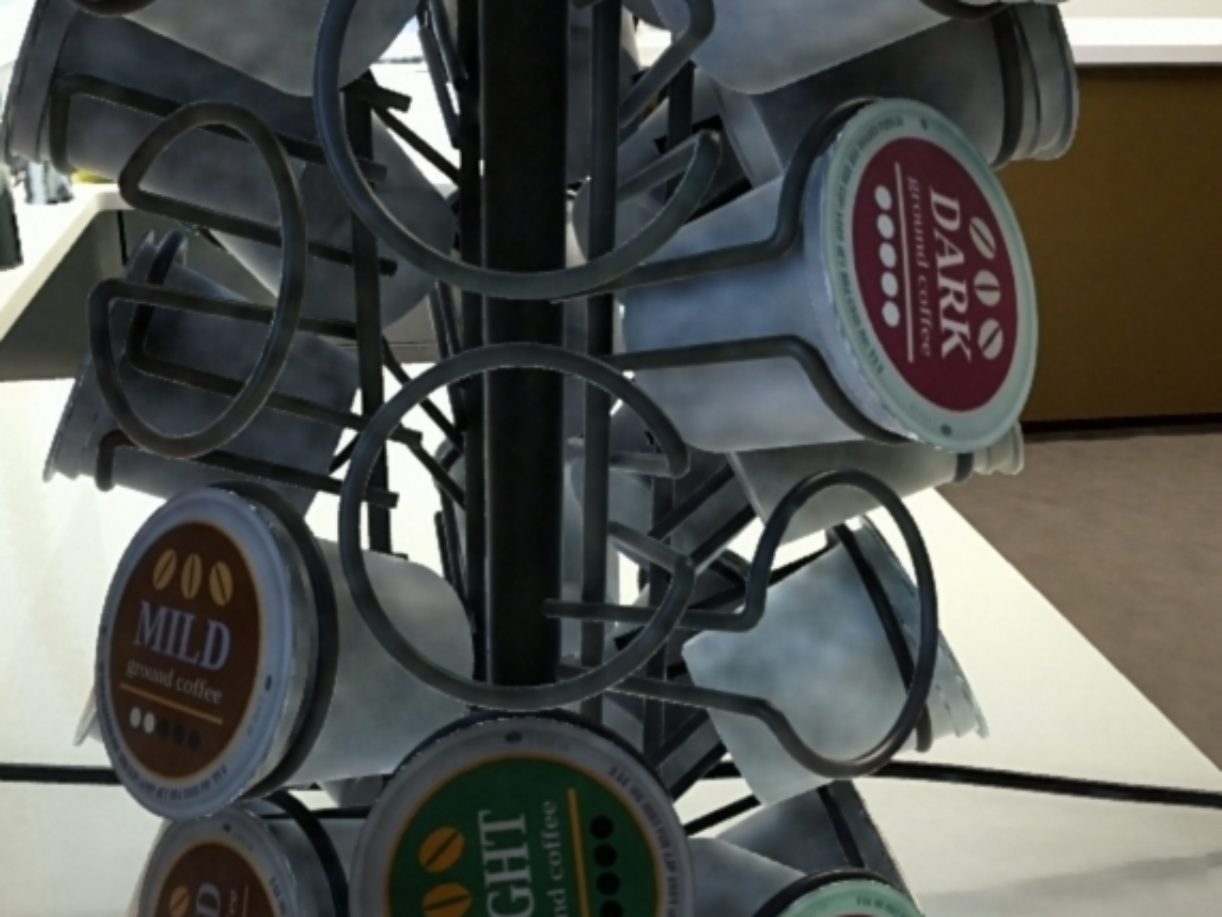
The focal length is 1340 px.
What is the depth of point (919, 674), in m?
0.228
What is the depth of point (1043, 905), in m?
0.365
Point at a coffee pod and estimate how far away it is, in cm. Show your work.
Location: (528, 915)
Edges: (348, 895), (695, 895)
Span in the image = 695 − 348 = 347 px
True span ≈ 5.1 cm
Distance = focal length × true span ÷ span in the image = 1340 × 5.1 ÷ 347 = 19.7 cm
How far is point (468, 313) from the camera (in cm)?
27.0
